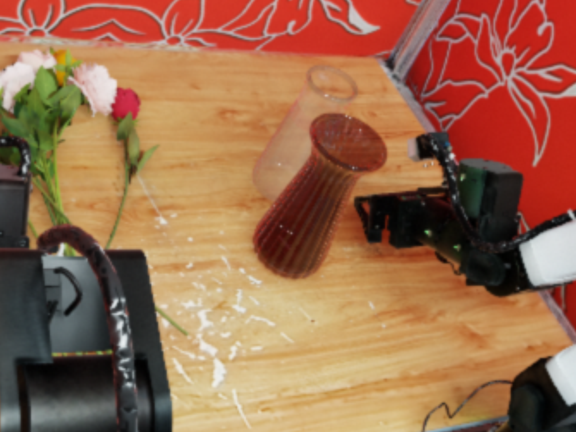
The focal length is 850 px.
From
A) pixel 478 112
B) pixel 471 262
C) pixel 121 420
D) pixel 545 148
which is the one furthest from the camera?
pixel 478 112

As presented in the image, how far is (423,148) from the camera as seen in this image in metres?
1.088

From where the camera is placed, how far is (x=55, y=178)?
1051mm

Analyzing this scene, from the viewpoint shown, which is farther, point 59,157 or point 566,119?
point 566,119

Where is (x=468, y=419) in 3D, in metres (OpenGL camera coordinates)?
(0.217, -0.246, -1.075)

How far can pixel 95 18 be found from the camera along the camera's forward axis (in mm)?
1287

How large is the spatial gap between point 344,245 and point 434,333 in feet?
0.547

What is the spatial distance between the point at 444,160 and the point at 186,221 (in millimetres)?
341

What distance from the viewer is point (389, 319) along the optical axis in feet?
3.737

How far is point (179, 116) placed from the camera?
126.2 centimetres

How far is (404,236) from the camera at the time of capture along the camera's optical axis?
3.629 ft

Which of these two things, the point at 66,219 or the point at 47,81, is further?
the point at 47,81

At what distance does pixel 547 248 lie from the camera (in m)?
0.926

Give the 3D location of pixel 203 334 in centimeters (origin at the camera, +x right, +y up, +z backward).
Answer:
(-10.0, -14.0, -100.4)

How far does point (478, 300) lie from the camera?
4.038 feet

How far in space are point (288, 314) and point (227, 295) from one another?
0.263ft

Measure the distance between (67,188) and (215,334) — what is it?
0.900ft
